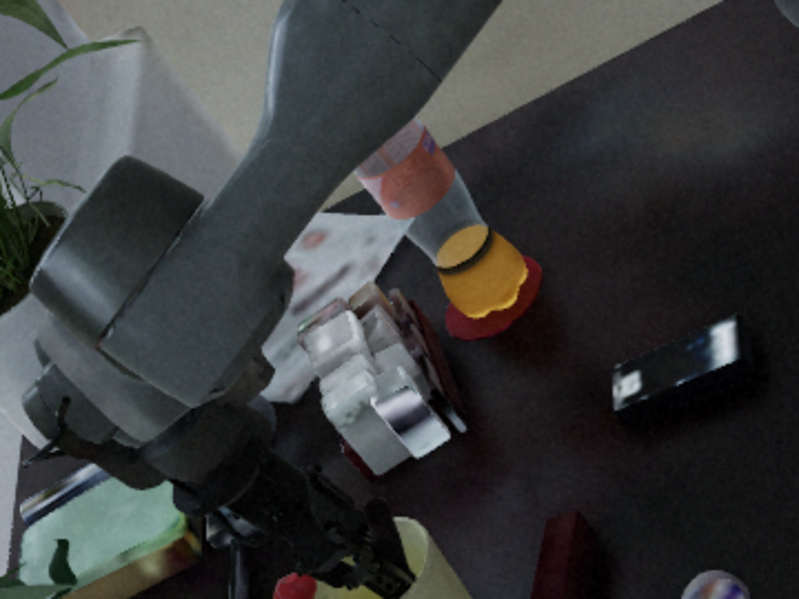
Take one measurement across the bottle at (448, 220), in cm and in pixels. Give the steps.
Physical size ~ 5.3 cm
Edges: (417, 245), (472, 203)
Apparent size = sqrt((472 - 417)**2 + (245 - 203)**2) = 69 px
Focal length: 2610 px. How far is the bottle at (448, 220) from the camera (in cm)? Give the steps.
Distance from the camera = focal length * physical size / apparent size = 2610 * 5.3 / 69 = 200.5 cm
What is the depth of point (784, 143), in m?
2.023
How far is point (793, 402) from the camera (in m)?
1.823
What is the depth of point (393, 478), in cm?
200.9
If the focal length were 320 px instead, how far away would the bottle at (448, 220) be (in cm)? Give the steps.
Distance from the camera = focal length * physical size / apparent size = 320 * 5.3 / 69 = 24.6 cm
